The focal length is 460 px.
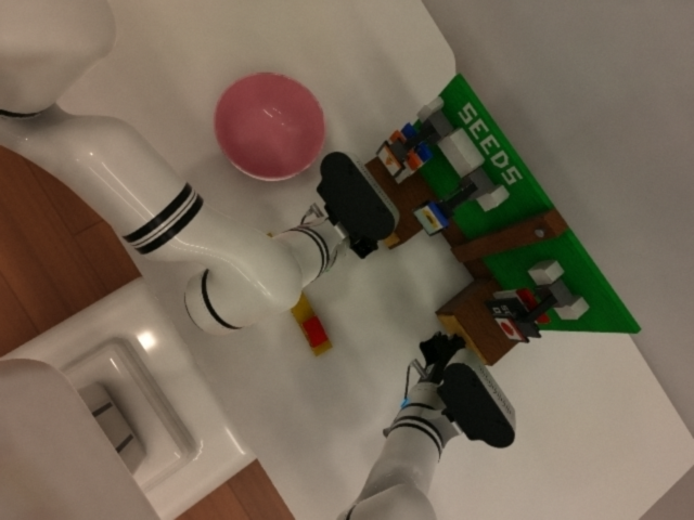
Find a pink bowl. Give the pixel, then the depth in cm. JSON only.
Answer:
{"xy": [284, 138], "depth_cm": 68.9}

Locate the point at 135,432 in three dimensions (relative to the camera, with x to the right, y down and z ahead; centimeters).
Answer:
(-43.6, 35.6, 95.0)

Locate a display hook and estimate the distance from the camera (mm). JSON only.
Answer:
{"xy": [508, 323], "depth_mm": 527}

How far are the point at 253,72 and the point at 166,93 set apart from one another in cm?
13.1

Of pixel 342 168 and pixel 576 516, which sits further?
pixel 576 516

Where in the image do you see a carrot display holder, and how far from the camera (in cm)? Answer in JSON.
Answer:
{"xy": [394, 166], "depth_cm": 52.5}

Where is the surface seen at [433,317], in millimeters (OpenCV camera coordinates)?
(133, 89, 711)

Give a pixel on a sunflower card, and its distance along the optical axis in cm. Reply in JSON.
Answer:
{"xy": [438, 219], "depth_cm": 50.2}

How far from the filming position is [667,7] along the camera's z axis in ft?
1.562

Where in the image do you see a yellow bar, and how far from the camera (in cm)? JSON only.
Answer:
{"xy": [313, 333], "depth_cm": 64.4}

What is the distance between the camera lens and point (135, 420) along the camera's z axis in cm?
95.2

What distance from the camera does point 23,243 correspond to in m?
1.268

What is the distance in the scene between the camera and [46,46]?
0.754 feet

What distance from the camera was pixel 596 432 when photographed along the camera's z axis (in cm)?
74.6

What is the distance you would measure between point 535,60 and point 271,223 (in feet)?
1.443

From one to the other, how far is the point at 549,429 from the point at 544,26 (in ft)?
1.939

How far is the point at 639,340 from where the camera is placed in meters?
0.773

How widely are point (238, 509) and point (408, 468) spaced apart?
1.072m

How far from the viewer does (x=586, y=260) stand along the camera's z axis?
1.611 feet

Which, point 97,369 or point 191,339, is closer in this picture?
point 191,339

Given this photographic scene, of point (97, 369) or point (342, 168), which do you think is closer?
point (342, 168)

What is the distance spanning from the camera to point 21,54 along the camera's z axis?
22.6cm
